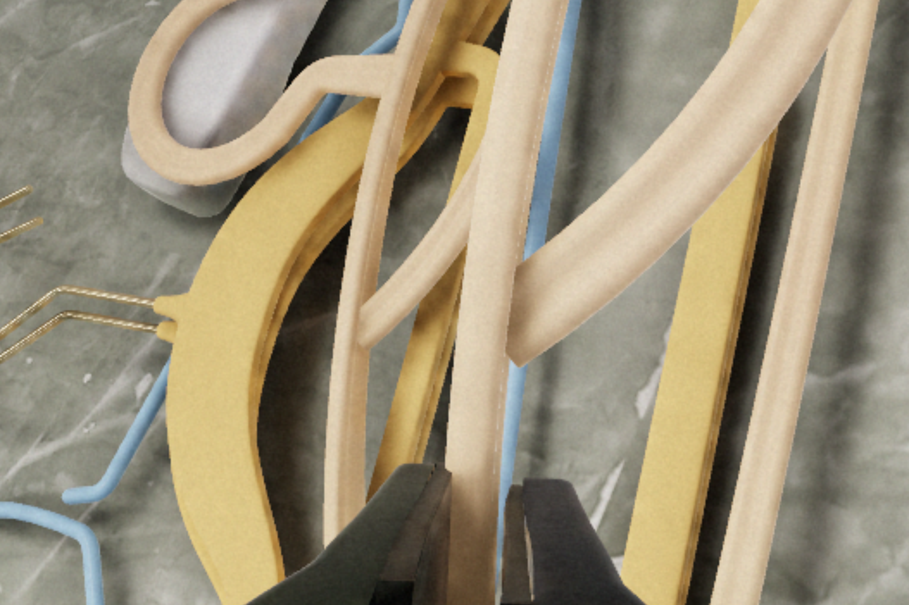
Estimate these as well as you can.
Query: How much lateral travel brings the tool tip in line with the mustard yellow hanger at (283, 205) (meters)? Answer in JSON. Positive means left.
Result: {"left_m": 0.061}
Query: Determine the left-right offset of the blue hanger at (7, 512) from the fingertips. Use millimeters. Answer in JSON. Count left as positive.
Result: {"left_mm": 134}
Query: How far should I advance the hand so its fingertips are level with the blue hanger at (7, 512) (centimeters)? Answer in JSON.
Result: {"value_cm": 11.5}
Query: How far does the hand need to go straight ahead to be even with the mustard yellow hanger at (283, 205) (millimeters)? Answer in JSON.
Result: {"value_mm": 162}
